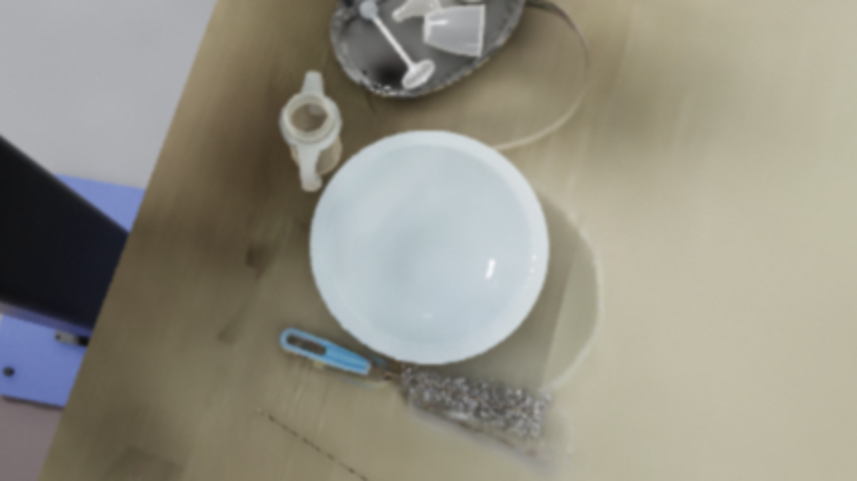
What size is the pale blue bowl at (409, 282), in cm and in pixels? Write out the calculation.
Physical size ≈ 20.4 cm
Edge pixels: (309, 247), (549, 247)
Size in pixels = 549 − 309 = 240 px
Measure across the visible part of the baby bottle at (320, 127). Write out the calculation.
Physical size ≈ 4.9 cm
Edge pixels: (286, 141), (339, 120)
Size in pixels = √((339 − 286)² + (141 − 120)²) = 57 px
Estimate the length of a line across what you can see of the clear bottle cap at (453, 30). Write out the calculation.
Physical size ≈ 5.4 cm
Edge pixels: (424, 30), (482, 30)
Size in pixels = 482 − 424 = 58 px
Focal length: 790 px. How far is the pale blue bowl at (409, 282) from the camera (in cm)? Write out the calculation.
Distance from the camera = focal length × physical size / size in pixels = 790 × 20.4 / 240 = 67.1 cm
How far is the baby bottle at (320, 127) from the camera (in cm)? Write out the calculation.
Distance from the camera = focal length × physical size / size in pixels = 790 × 4.9 / 57 = 67.9 cm
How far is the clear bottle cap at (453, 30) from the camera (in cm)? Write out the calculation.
Distance from the camera = focal length × physical size / size in pixels = 790 × 5.4 / 58 = 73.6 cm
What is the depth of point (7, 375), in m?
1.421
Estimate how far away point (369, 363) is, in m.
0.701
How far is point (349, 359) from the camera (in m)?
0.702
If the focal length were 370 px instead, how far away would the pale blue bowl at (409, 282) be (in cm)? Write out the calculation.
Distance from the camera = focal length × physical size / size in pixels = 370 × 20.4 / 240 = 31.4 cm
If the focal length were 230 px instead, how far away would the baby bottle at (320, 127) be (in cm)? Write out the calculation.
Distance from the camera = focal length × physical size / size in pixels = 230 × 4.9 / 57 = 19.8 cm
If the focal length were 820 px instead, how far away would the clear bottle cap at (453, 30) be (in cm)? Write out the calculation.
Distance from the camera = focal length × physical size / size in pixels = 820 × 5.4 / 58 = 76.3 cm
